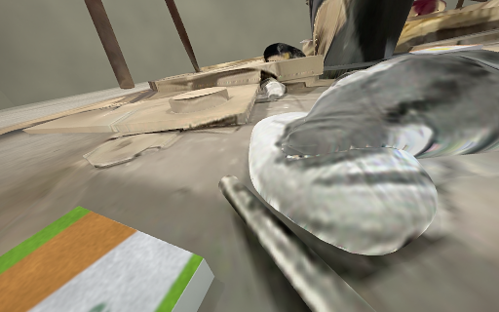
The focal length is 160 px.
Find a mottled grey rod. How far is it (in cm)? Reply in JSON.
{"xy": [306, 262], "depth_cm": 5.6}
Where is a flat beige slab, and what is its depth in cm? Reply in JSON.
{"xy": [210, 117], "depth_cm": 23.8}
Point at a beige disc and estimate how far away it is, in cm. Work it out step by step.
Location: (195, 99)
Opposite edges: (171, 107), (227, 93)
Span in pixels = √((227 − 171)² + (107 − 93)²) = 58 px
Real span ≈ 10.2 cm
Distance = focal length × real span / span in pixels = 160 × 10.2 / 58 = 28.1 cm
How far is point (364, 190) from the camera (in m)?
0.069
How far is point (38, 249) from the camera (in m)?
0.078
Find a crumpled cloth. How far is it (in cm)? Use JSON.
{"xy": [446, 105], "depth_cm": 9.3}
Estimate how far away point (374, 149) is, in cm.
8.3
